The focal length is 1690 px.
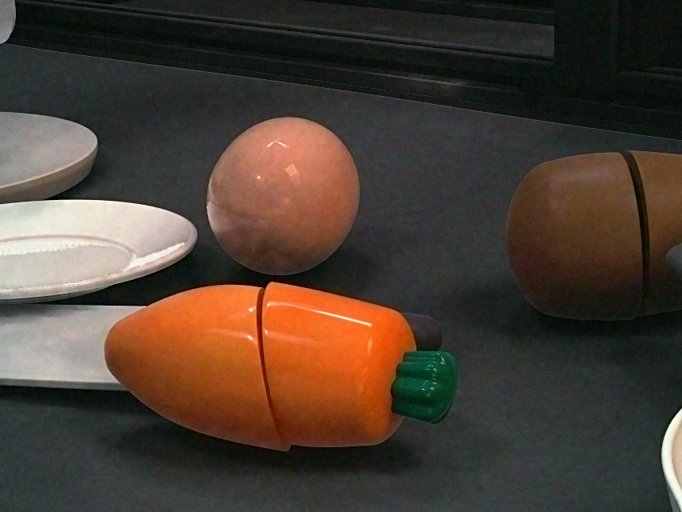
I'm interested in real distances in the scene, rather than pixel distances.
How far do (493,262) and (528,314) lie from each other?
4.7cm

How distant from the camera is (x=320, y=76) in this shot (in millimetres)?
765

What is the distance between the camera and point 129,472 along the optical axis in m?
0.371

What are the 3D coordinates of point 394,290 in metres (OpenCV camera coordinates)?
(0.015, 0.010, 0.481)

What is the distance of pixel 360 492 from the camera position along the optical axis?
0.357 metres

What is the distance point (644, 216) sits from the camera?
0.428m

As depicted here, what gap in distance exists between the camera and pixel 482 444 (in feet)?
1.239

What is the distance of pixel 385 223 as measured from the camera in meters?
0.544

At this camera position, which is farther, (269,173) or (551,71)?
(551,71)

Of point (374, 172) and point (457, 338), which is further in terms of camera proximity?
point (374, 172)

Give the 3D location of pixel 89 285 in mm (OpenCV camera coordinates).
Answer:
(-68, 8, 458)

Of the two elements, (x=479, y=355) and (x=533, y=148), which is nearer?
(x=479, y=355)

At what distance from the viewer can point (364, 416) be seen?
355 millimetres

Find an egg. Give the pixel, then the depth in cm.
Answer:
(289,214), 46.9 cm

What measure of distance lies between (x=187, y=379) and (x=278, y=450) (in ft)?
0.097

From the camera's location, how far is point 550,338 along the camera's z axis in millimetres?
439

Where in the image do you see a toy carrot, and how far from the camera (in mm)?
(316, 359), 356 mm

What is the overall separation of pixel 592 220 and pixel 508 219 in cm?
2.7

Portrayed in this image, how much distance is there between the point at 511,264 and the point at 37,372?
0.411ft
